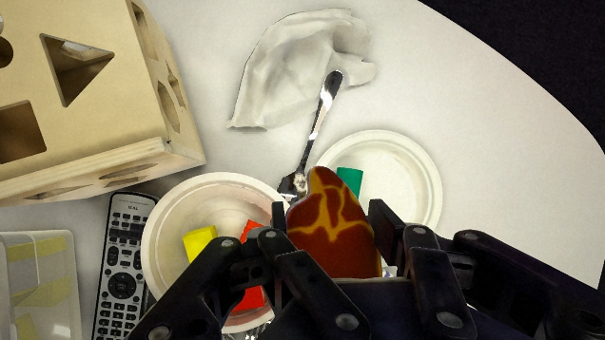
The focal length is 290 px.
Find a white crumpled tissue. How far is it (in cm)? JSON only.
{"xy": [280, 71], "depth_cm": 30.1}
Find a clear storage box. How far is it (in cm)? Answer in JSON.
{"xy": [48, 308], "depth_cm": 27.1}
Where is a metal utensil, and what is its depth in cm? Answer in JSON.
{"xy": [287, 186], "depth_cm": 32.6}
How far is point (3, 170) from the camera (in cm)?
19.0
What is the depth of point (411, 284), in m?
0.094
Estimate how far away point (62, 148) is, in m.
0.190
